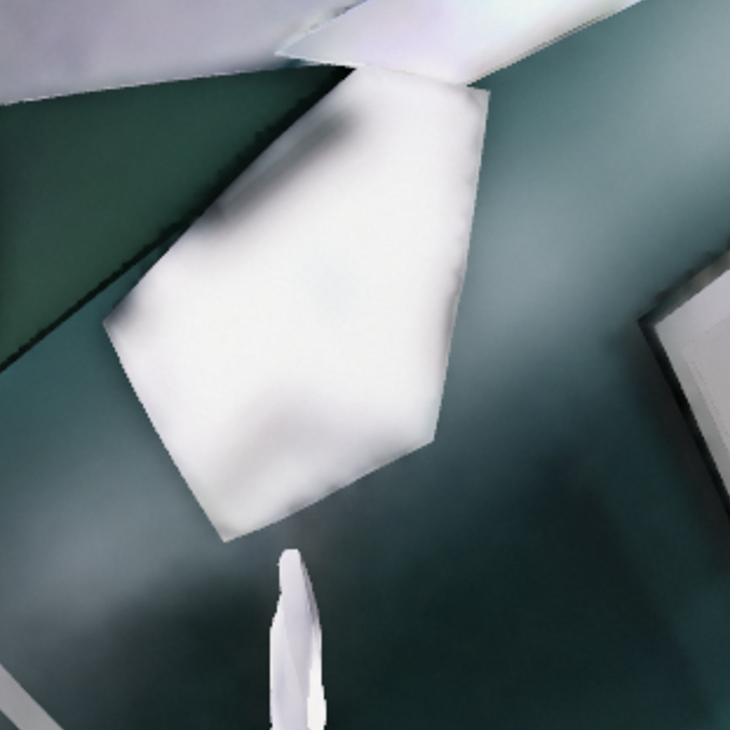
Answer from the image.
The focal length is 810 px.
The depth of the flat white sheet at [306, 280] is 16.1 centimeters.
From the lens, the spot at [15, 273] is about 17.2 centimeters away.
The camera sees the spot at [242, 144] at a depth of 17.3 centimeters.
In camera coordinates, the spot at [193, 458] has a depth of 16.8 centimeters.
